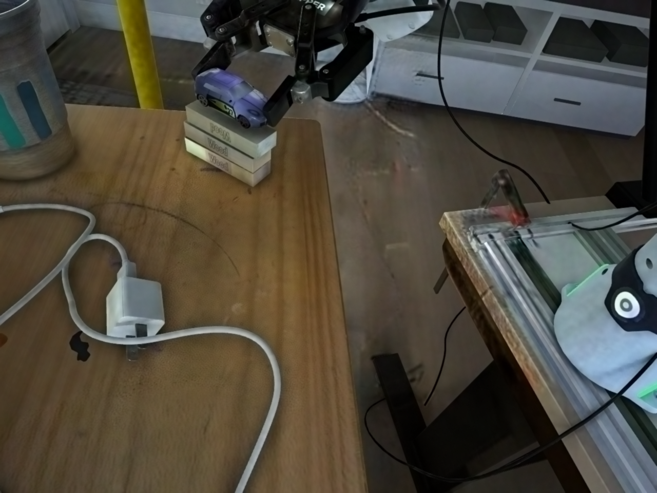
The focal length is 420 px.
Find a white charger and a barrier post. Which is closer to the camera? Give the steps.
White charger: pixel (142, 312), depth: about 23.9 cm
Barrier post: pixel (140, 69), depth: about 111.0 cm
Compare the depths: 23.9 < 111.0
Closer: white charger
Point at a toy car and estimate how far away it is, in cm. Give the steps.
Position in the image: (224, 84)
Edge pixels: (196, 77), (262, 113)
Span in the image = sqrt((262 - 196)^2 + (113 - 77)^2) = 75 px
True span: about 6.1 cm
Depth = focal length * true span / span in the image = 420 * 6.1 / 75 = 34.2 cm
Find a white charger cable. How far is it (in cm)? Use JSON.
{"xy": [6, 316], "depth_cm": 22.3}
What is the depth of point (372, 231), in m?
1.641
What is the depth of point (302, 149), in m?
0.402
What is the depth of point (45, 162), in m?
0.328
